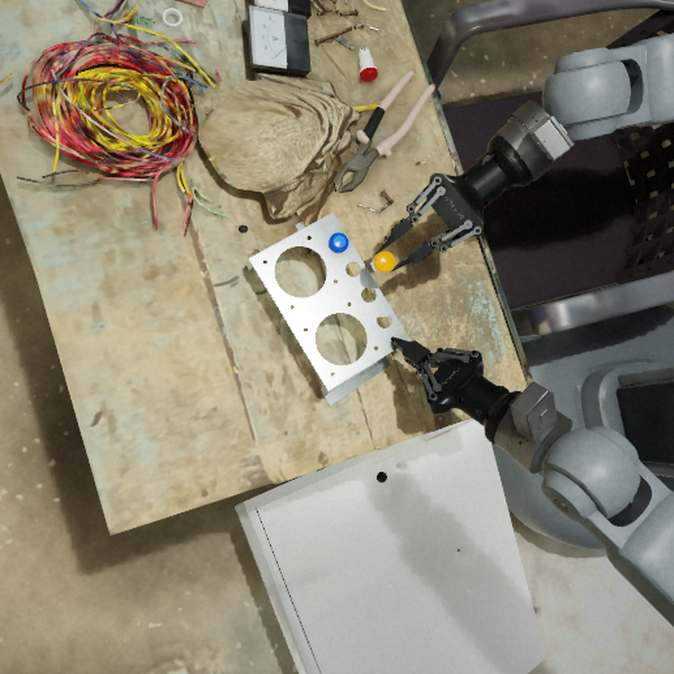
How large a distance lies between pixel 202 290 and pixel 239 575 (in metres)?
0.899

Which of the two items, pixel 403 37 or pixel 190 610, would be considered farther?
pixel 190 610

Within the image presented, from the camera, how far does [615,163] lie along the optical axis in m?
1.474

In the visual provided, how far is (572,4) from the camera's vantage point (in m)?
1.206

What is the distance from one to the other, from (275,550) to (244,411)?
1.918 feet

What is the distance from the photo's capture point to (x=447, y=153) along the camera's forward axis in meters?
1.072

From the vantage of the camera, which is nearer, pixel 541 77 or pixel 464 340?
pixel 464 340

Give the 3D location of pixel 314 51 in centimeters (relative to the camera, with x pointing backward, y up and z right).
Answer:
(-105.1, 43.2, -3.4)

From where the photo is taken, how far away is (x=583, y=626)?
5.803ft

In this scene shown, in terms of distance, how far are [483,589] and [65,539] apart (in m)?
0.929

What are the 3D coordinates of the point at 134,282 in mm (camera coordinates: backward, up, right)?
(-946, 75, -278)

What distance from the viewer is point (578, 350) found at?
1570mm

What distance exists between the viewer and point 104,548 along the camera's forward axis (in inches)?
61.44

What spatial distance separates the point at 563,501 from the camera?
0.734 m

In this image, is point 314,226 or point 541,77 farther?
point 541,77

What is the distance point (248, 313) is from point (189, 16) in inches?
17.82

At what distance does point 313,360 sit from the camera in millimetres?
919
